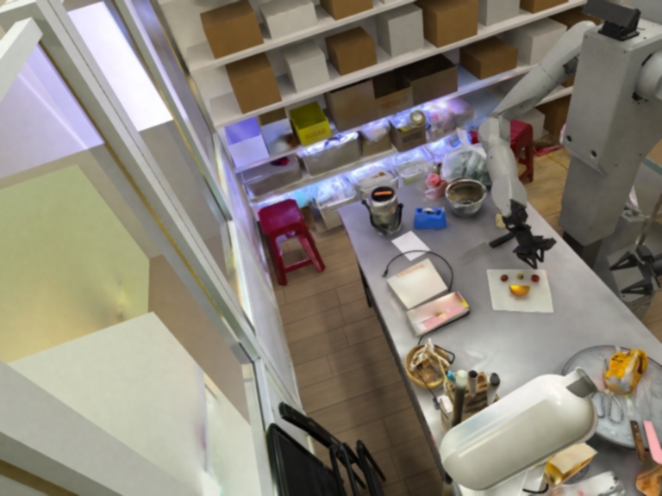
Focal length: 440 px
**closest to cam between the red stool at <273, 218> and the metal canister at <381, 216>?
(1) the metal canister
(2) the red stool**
(1)

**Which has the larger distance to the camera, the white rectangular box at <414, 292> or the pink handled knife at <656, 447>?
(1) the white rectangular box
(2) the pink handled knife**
(1)

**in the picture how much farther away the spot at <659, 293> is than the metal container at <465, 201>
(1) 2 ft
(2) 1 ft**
(2)

